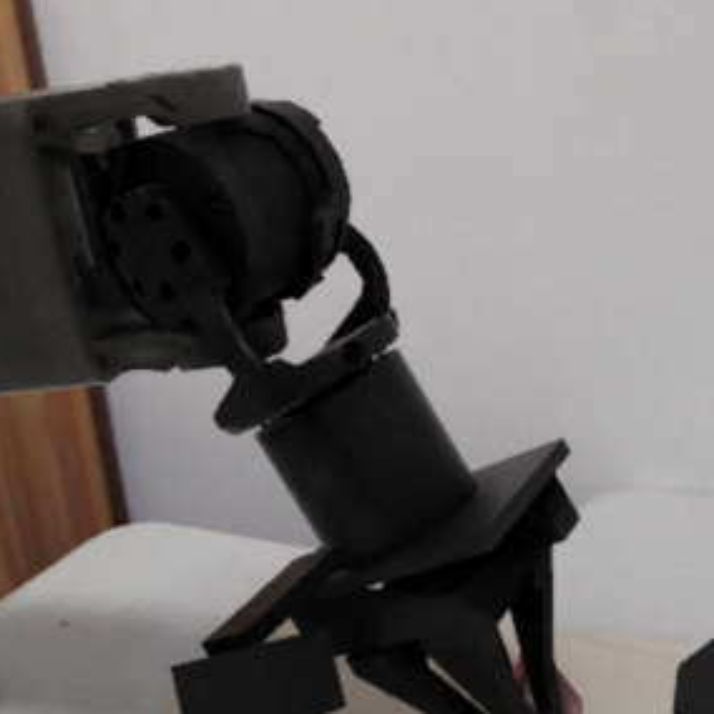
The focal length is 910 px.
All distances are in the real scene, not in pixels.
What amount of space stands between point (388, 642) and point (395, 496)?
0.051 m

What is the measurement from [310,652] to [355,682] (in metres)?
0.333

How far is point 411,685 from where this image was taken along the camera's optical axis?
294 mm

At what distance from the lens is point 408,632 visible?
0.935 feet

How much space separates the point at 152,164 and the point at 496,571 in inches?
6.55

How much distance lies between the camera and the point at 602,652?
0.551 m

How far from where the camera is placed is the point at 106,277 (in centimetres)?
36.2

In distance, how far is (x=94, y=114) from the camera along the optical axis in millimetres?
281

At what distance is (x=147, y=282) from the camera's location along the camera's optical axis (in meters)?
0.280

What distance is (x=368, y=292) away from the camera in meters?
0.329

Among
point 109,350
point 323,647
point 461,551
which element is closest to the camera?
point 323,647

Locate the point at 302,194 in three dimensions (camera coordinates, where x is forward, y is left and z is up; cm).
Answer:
(29.6, 1.8, 5.0)

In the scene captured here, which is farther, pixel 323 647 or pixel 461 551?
pixel 461 551

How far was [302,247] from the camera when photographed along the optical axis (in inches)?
11.82

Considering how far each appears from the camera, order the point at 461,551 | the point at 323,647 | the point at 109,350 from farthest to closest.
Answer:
1. the point at 109,350
2. the point at 461,551
3. the point at 323,647

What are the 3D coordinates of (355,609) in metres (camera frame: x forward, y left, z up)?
(0.297, 0.001, -0.085)

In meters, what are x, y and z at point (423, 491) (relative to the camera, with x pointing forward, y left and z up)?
(0.285, -0.021, -0.043)

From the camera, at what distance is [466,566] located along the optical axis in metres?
0.308

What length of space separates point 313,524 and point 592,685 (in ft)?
0.986

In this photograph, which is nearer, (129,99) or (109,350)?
(129,99)

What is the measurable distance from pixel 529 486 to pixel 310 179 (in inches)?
4.66

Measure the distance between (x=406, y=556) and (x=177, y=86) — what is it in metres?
0.156
